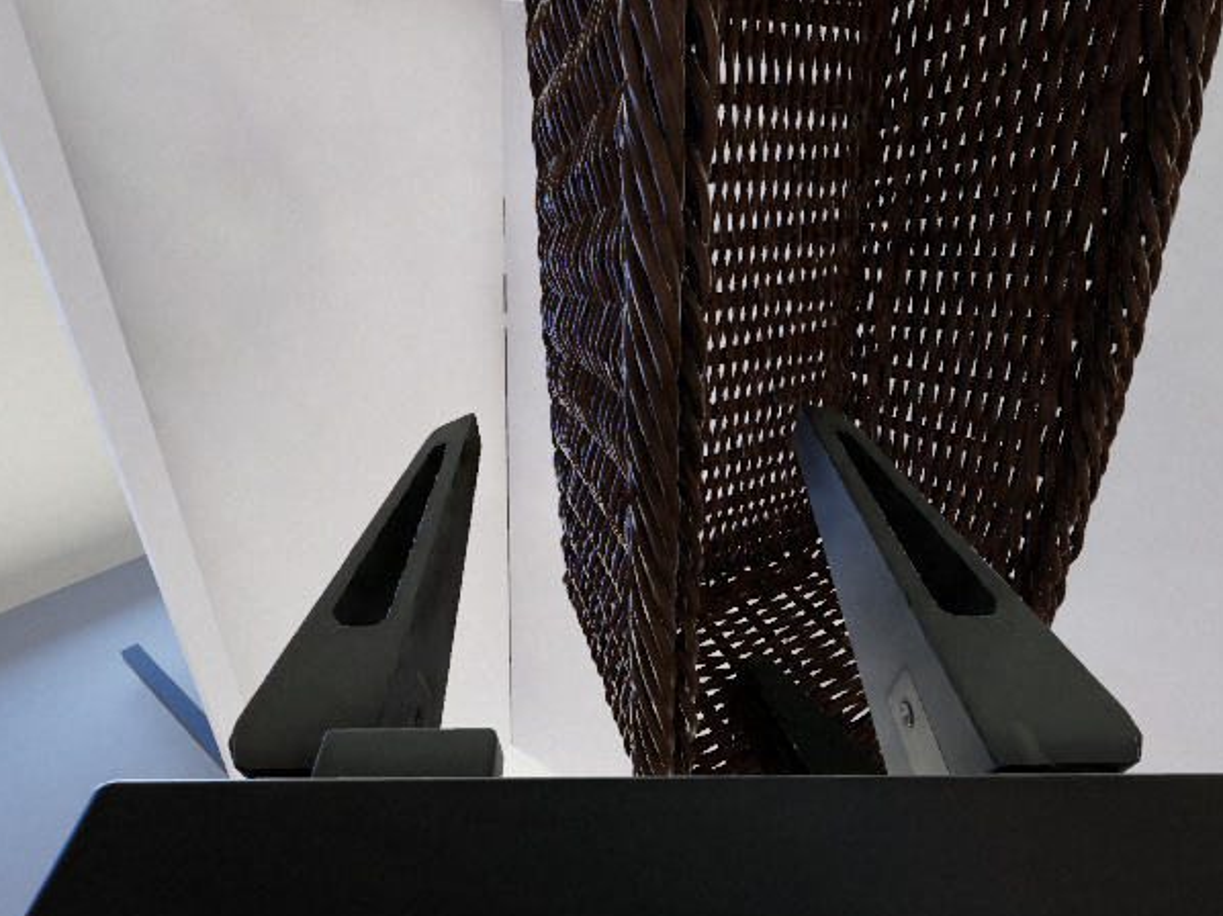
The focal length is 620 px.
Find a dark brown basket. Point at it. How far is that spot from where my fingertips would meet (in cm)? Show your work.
Where the fingertips would meet: pixel (637, 434), depth ≈ 12.5 cm
Dark brown basket: pixel (612, 201), depth ≈ 13.9 cm
Forward = object depth - fingertip depth = 13.9 - 12.5 = 1.4 cm
Right of the fingertips ≈ -0.4 cm
Down from the fingertips ≈ -5.4 cm
Straight-line distance = sqrt(forward^2 + right^2 + down^2) = sqrt(1.4^2 + (-0.4)^2 + (-5.4)^2) = 5.6 cm
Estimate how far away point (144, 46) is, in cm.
39.9
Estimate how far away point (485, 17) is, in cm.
57.9
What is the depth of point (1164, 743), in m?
0.492
